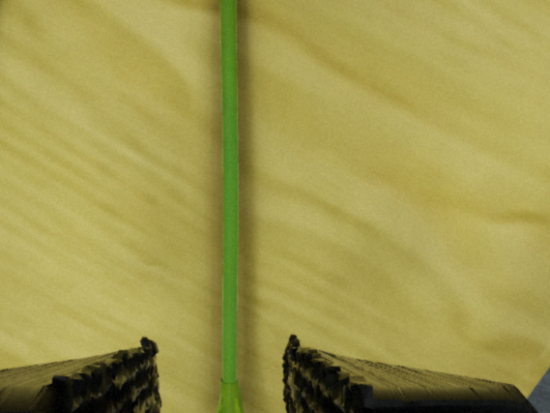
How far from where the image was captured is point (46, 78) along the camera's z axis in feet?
0.729

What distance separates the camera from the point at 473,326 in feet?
0.819

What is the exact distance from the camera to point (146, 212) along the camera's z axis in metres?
0.234

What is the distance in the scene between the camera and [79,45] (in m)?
0.220

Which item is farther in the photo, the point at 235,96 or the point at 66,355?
the point at 66,355

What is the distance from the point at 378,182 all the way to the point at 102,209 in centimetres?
10.1

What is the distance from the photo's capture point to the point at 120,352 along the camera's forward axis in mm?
112

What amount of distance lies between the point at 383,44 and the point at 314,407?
0.153 meters

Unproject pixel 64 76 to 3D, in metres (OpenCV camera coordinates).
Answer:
(-0.074, -0.045, 0.222)

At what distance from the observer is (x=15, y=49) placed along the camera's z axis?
0.720ft

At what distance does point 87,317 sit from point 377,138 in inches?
5.01

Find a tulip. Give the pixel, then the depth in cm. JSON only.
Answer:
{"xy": [229, 103], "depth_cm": 21.6}

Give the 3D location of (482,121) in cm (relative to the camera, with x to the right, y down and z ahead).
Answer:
(7.3, -3.0, 23.3)

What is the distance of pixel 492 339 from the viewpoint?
0.251 m

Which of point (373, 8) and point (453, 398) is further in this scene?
point (373, 8)

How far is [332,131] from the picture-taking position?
0.231m

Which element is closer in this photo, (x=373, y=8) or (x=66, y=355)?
(x=373, y=8)

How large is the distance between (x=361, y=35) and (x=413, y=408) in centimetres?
17.2
